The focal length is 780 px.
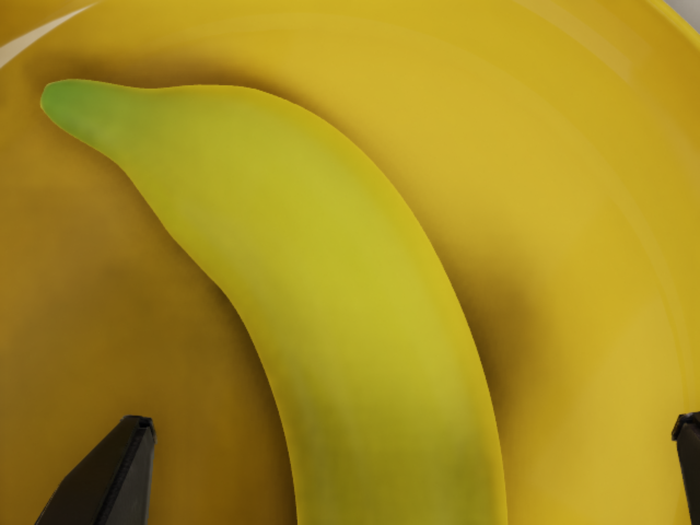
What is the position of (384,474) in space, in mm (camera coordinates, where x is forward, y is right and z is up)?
(115, 5, -31)

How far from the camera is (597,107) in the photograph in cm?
15.2

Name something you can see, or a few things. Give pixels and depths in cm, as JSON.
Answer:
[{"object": "yellow banana", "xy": [323, 234], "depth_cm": 12.0}]

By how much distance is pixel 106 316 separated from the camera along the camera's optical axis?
0.152 meters

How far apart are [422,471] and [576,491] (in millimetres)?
47

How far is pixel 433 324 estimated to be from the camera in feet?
0.395

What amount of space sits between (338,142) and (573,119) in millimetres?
52

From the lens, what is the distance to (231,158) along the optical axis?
4.86 inches

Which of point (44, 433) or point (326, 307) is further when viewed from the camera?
point (44, 433)

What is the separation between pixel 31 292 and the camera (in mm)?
153

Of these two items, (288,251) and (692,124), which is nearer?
(288,251)

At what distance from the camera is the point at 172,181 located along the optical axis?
126mm

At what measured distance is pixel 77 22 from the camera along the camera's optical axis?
154 mm

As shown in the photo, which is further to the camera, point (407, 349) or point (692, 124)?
point (692, 124)

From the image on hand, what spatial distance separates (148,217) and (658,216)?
9.9cm

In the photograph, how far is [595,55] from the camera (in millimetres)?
149

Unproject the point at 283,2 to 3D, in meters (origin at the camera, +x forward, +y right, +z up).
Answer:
(0.157, -0.013, 0.052)
